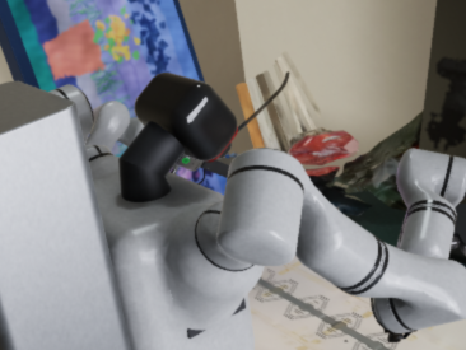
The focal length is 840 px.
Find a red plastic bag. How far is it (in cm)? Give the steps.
Position in the image: (307, 150)
Edge pixels: (289, 146), (357, 146)
Apparent size = 357 - 289 = 68 px
Actual size: about 15.8 cm
Depth = focal length * actual size / apparent size = 840 * 15.8 / 68 = 195.2 cm
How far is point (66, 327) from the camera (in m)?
0.97
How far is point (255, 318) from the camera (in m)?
1.53
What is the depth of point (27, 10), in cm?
165.7
